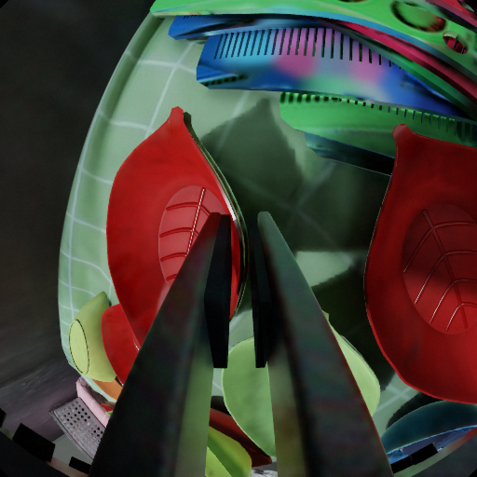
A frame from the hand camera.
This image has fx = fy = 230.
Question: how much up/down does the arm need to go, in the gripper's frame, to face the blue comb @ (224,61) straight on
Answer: up 70 mm

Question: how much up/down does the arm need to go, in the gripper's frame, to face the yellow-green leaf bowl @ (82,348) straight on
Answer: down 122 mm

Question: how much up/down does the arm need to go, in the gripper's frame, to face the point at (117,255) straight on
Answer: down 17 mm

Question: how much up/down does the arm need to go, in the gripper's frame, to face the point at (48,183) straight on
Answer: up 19 mm

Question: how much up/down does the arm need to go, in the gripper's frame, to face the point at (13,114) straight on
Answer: up 69 mm

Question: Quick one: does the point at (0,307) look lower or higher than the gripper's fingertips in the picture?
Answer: lower

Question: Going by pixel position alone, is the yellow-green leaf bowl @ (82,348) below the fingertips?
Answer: yes

